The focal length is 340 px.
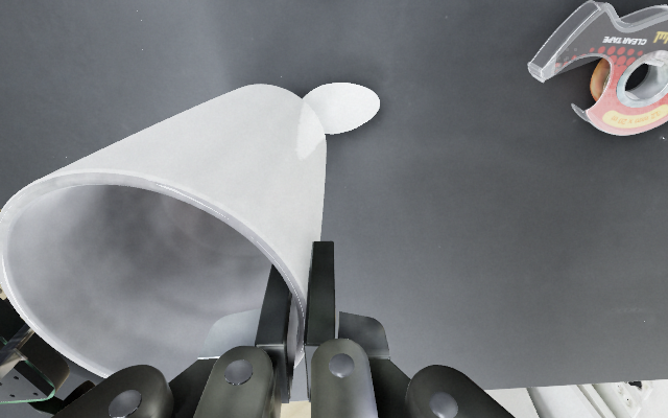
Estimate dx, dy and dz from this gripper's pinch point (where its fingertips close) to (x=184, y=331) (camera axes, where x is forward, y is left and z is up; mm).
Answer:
(22, 49, -29)

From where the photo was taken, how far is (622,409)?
1179 mm

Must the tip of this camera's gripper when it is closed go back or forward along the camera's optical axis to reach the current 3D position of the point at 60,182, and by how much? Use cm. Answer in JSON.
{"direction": "back", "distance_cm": 3.7}

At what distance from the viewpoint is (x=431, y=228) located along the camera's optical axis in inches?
10.51

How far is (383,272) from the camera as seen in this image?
0.294 metres

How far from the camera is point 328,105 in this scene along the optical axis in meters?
0.218

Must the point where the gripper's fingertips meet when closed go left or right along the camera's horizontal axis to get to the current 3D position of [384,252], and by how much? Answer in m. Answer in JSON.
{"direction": "right", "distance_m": 0.050}

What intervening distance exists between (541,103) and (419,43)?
0.288ft

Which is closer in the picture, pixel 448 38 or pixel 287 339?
pixel 287 339

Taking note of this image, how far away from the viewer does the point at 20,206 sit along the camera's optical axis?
2.98 inches

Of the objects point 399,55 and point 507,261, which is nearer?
point 399,55

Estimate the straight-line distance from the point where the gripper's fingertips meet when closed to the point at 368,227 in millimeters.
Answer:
165

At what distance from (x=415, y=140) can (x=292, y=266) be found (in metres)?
0.173

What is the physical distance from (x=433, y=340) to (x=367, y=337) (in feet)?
0.970

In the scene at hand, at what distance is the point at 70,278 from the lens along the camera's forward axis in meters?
0.109

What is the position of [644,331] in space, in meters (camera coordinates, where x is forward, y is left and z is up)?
(0.319, -0.293, -0.116)

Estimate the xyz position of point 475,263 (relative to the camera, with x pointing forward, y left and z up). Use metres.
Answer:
(0.284, -0.119, -0.046)

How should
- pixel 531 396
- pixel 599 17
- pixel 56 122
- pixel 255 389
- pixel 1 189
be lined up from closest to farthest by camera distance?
pixel 255 389 → pixel 599 17 → pixel 56 122 → pixel 1 189 → pixel 531 396

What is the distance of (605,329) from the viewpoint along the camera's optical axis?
1.048ft

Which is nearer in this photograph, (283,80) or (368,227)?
(283,80)

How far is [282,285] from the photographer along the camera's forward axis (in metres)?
0.085

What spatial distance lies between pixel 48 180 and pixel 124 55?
0.177 m

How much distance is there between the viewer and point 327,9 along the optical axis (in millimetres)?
191

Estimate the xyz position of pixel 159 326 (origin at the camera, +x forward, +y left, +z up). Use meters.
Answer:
(0.128, 0.066, -0.044)

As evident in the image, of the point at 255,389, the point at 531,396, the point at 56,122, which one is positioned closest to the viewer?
the point at 255,389

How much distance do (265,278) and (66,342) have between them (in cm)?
7.1

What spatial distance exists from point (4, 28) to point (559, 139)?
0.355 m
